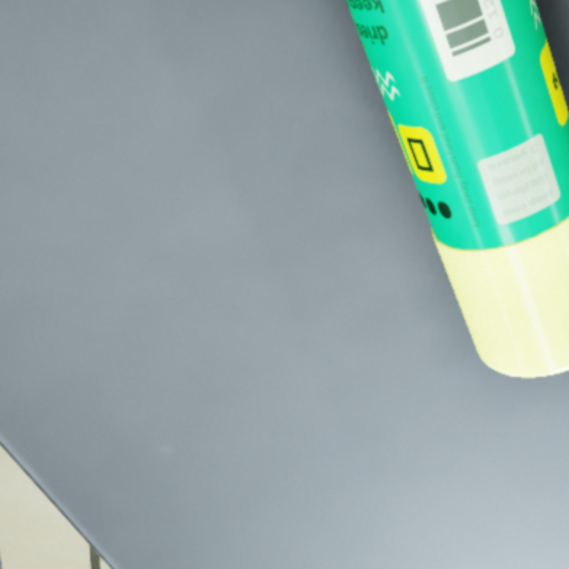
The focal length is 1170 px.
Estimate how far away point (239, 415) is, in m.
0.260
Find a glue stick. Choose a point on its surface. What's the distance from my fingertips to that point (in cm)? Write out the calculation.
Where the fingertips would meet: pixel (380, 521), depth ≈ 8.7 cm
Glue stick: pixel (512, 138), depth ≈ 19.5 cm
Forward = object depth − fingertip depth = 19.5 − 8.7 = 10.8 cm
Right of the fingertips ≈ 2.4 cm
Down from the fingertips ≈ -4.3 cm
Straight-line distance = √(forward² + right² + down²) = √(10.8² + 2.4² + (-4.3)²) = 11.9 cm
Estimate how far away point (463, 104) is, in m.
0.191
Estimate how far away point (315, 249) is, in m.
0.239
